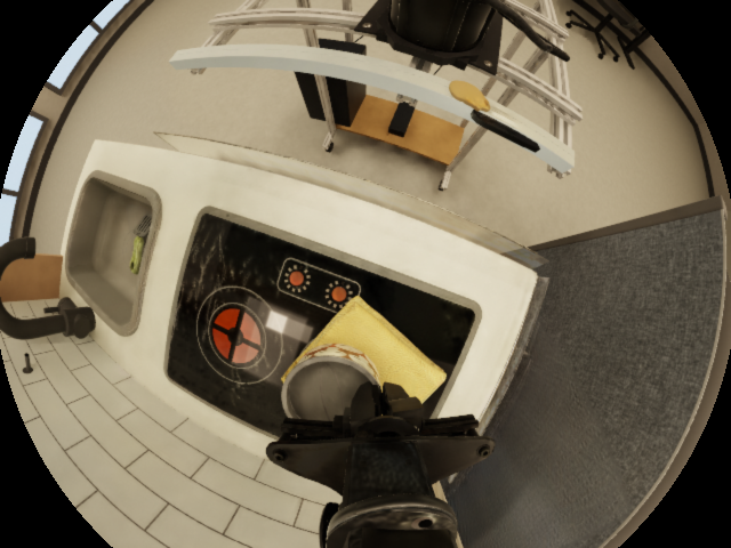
Could you figure out which of the point at (x=540, y=250) and the point at (x=473, y=251) is farther away?
point at (x=540, y=250)
At what distance from the camera does the point at (x=393, y=348) appear? In cm, please. Just the number.
19.2
Let me know whether the point at (x=615, y=388) is farther from the camera than 7cm.
Yes.
How far from the camera would you say the point at (x=118, y=178) is? In cm, please. Just the number.
20.5
What distance is the point at (x=150, y=164) from the camera at? In cm, please. Just the number.
21.0
How far does the camera sit from the point at (x=452, y=264)? In cm, please. Just the number.
20.9
The point at (x=540, y=250) and the point at (x=150, y=164): distance? In cm, please. Just the number.
70.0
